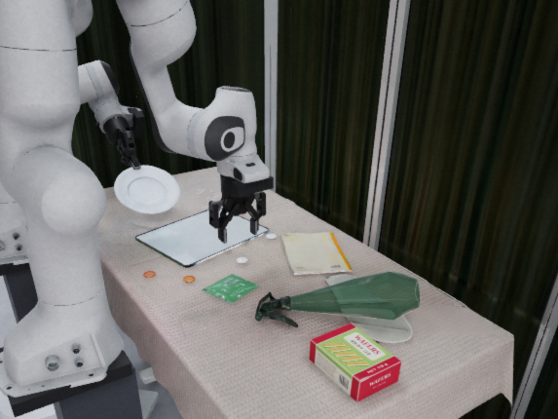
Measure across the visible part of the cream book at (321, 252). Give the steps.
Actual size ≈ 14.7 cm
Opposite edges: (286, 254), (342, 251)
Size in the image = √((342 − 286)² + (254 − 251)²) = 56 px
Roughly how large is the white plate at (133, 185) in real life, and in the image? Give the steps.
Actual size ≈ 18.4 cm
Opposite edges: (114, 190), (180, 190)
Size in the image = 180 − 114 = 66 px
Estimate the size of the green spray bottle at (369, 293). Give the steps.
Actual size ≈ 21.2 cm
Opposite edges: (316, 289), (419, 298)
Size in the image = √((419 − 316)² + (298 − 289)²) = 103 px
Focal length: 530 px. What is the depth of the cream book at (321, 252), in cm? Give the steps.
Depth = focal length × actual size / size in the image = 530 × 14.7 / 56 = 139.1 cm
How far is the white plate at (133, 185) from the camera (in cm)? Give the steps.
Depth = focal length × actual size / size in the image = 530 × 18.4 / 66 = 147.8 cm
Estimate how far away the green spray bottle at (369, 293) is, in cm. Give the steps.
Depth = focal length × actual size / size in the image = 530 × 21.2 / 103 = 109.1 cm
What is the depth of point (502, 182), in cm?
132.8
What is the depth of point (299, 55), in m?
1.721
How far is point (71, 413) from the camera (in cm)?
96.2
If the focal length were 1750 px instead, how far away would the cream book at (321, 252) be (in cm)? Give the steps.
Depth = focal length × actual size / size in the image = 1750 × 14.7 / 56 = 459.4 cm
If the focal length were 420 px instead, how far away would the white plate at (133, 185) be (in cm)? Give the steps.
Depth = focal length × actual size / size in the image = 420 × 18.4 / 66 = 117.1 cm
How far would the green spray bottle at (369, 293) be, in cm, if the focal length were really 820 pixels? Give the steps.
Depth = focal length × actual size / size in the image = 820 × 21.2 / 103 = 168.8 cm
